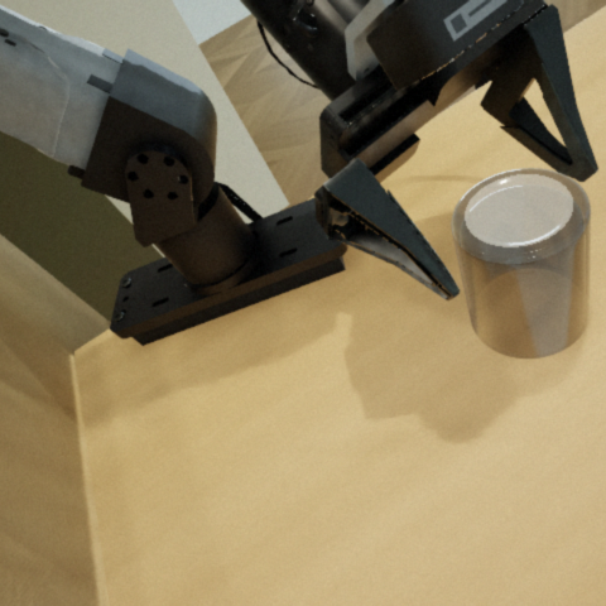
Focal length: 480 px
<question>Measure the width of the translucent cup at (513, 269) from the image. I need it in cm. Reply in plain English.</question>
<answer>roughly 6.5 cm</answer>
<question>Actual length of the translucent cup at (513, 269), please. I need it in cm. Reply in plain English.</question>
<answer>Best guess, 10.6 cm.</answer>
